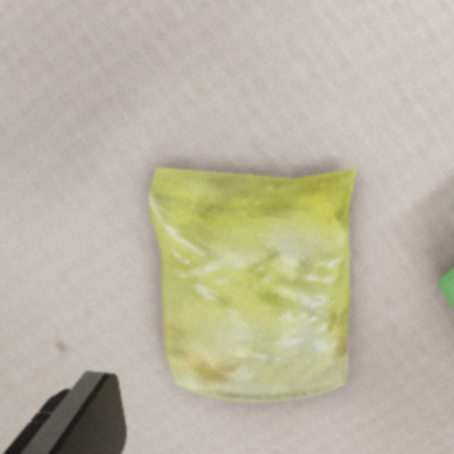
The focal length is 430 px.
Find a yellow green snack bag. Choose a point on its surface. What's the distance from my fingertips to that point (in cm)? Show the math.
Where the fingertips would meet: pixel (294, 398), depth ≈ 10.0 cm
Yellow green snack bag: pixel (286, 252), depth ≈ 17.7 cm
Ahead = object depth - fingertip depth = 17.7 - 10.0 = 7.7 cm
Right of the fingertips ≈ 0.1 cm
Down from the fingertips ≈ -3.2 cm
Straight-line distance = √(ahead² + right² + down²) = √(7.7² + 0.1² + (-3.2)²) = 8.3 cm
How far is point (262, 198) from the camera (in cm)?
18.3
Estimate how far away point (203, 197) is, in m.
0.182
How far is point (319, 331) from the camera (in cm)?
18.3
